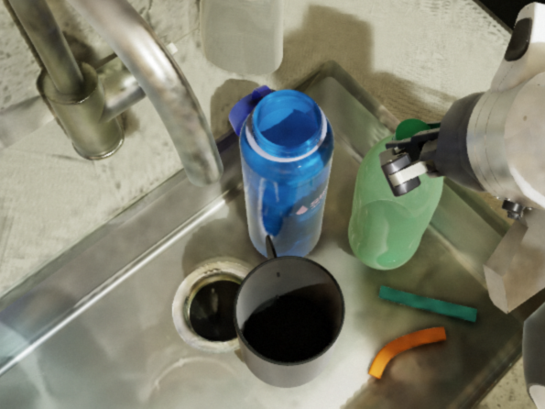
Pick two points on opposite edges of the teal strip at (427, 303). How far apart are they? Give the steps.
True span ≈ 12.2 cm
Edge pixels: (379, 291), (476, 315)
Span in the image = √((476 - 379)² + (315 - 291)²) = 100 px
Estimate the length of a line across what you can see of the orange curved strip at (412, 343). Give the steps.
True span ≈ 10.4 cm
Edge pixels: (368, 370), (442, 326)
Span in the image = √((442 - 368)² + (370 - 326)²) = 86 px
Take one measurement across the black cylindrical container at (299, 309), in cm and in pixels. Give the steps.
True span ≈ 10.6 cm
Edge pixels: (236, 292), (335, 345)
Span in the image = √((335 - 236)² + (345 - 292)²) = 112 px
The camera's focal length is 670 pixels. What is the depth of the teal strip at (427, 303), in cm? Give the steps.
Distance from the camera = focal length × true span / span in the image = 670 × 12.2 / 100 = 81.7 cm
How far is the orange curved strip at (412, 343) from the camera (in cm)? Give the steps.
Distance from the camera = focal length × true span / span in the image = 670 × 10.4 / 86 = 81.0 cm
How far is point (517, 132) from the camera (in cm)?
37.8
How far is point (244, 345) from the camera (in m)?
0.62
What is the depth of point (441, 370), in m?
0.79
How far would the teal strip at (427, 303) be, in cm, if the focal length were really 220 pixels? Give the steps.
Distance from the camera = focal length × true span / span in the image = 220 × 12.2 / 100 = 26.8 cm
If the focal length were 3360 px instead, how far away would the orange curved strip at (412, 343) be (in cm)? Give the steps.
Distance from the camera = focal length × true span / span in the image = 3360 × 10.4 / 86 = 406.3 cm
